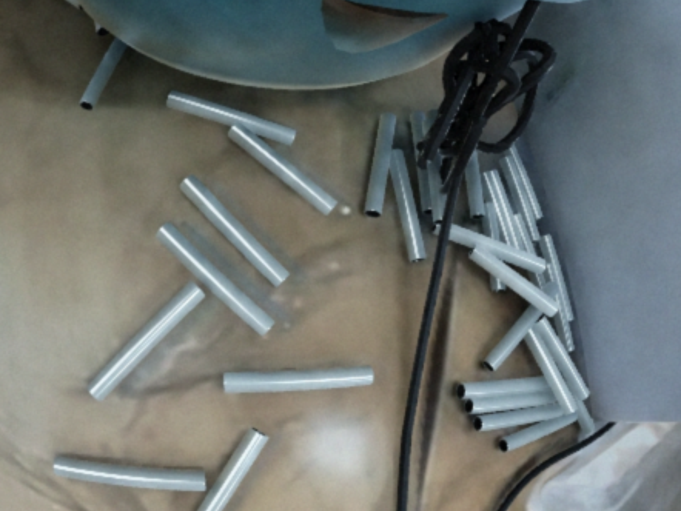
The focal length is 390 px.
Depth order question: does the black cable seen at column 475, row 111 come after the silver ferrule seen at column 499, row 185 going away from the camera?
no
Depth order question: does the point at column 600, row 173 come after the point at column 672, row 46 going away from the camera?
yes
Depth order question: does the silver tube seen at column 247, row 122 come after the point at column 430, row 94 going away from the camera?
no
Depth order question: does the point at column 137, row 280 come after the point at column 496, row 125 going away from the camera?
no
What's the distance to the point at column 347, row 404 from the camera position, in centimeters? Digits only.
8.0
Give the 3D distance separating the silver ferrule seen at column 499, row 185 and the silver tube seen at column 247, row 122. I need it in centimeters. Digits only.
7.2
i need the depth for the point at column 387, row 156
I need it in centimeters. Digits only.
9.5
